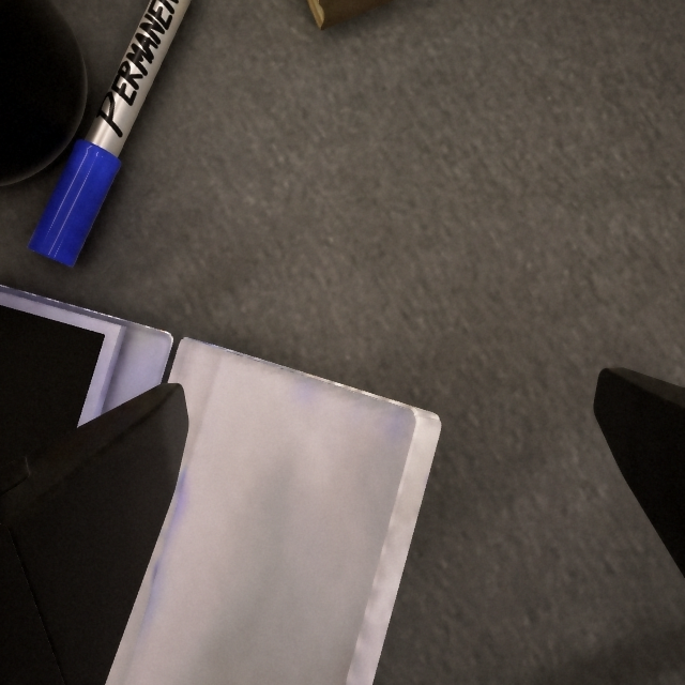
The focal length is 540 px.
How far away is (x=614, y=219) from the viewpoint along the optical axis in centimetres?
20.5

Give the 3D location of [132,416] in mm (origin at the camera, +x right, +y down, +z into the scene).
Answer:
(-34, 12, 89)

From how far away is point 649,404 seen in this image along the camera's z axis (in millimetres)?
92

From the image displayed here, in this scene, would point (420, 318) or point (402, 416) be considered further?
point (420, 318)

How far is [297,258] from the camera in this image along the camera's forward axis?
0.206m

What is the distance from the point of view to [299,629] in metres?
0.129

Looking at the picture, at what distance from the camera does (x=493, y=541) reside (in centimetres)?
20.1

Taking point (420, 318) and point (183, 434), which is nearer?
point (183, 434)

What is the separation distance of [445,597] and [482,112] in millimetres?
184

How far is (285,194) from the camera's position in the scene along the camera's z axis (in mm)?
209

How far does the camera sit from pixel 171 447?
10.0cm

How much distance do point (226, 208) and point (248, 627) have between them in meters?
0.144

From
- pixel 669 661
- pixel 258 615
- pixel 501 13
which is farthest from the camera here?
pixel 501 13

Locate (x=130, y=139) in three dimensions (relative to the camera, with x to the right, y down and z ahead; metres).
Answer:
(-0.083, -0.079, 0.212)

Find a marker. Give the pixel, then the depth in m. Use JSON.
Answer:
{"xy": [162, 26], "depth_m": 0.201}

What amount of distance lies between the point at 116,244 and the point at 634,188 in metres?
0.199

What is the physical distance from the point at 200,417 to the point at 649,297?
17.3 cm

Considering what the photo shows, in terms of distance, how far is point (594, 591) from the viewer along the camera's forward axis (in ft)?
0.655
